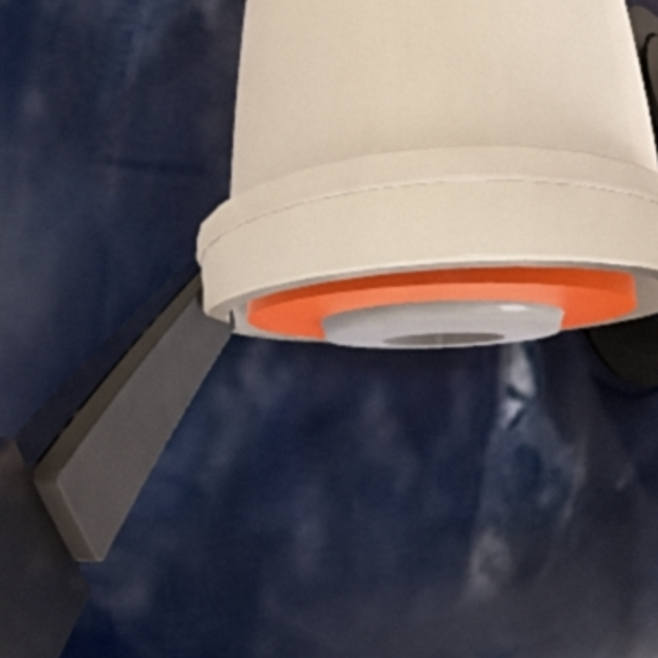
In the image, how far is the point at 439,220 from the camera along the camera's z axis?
0.062 m

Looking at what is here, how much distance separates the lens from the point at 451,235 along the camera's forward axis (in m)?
0.062

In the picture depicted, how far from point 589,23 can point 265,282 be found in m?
0.056

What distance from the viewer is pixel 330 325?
0.311 ft

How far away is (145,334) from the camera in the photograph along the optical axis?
0.077 metres

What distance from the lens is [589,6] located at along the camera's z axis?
74mm

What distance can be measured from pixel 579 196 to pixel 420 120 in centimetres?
2.0

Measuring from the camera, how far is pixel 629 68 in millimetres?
78

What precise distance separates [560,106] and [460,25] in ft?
0.053

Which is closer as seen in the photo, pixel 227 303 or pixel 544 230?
pixel 544 230

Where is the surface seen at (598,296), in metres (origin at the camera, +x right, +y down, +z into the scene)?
(0.037, -0.005, 0.079)

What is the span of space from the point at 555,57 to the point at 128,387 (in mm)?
65

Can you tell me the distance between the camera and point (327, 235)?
67 millimetres

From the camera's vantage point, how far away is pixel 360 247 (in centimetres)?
6.5

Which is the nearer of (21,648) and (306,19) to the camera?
(21,648)

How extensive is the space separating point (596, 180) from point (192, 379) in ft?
0.190

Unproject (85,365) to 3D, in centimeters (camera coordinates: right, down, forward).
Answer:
(-2.9, 0.4, 7.1)

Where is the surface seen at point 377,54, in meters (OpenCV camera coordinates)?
(0.005, -0.034, 0.071)

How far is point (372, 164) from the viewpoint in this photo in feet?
0.210
